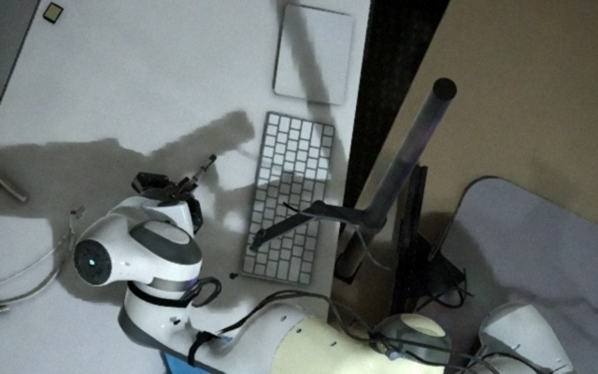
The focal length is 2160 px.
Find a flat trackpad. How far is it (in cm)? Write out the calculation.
Location: (303, 54)
Opposite edges: (279, 50), (347, 59)
Apparent size = √((347 - 279)² + (59 - 50)²) = 69 px
Actual size ≈ 11.5 cm
Distance = focal length · actual size / apparent size = 2160 · 11.5 / 69 = 360.0 cm
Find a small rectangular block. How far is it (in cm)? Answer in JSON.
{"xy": [51, 15], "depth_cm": 354.1}
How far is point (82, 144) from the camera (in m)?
3.48
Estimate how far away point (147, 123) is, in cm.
350.8
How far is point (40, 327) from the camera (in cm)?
337.7
